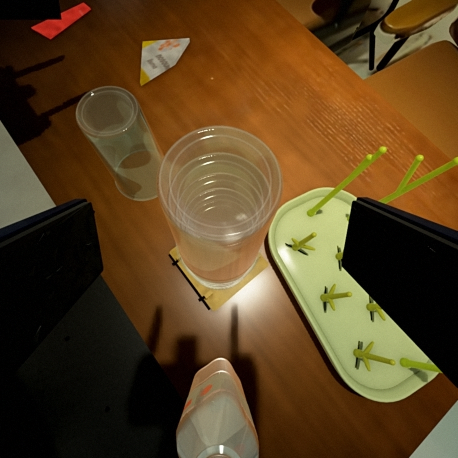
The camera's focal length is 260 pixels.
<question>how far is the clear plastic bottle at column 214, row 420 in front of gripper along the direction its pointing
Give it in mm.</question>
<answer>43 mm</answer>
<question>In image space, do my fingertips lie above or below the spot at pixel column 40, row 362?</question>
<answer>above</answer>
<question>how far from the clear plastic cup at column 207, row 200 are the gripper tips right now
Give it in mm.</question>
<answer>54 mm</answer>
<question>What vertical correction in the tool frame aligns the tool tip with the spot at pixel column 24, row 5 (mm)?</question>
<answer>up by 178 mm</answer>
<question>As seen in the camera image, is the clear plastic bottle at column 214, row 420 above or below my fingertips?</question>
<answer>below</answer>
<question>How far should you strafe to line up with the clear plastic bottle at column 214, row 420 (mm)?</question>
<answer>left by 8 mm</answer>
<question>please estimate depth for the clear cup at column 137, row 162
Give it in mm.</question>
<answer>329 mm</answer>
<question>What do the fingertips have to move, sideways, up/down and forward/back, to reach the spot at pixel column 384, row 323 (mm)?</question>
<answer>right by 226 mm, down by 212 mm, forward by 200 mm</answer>
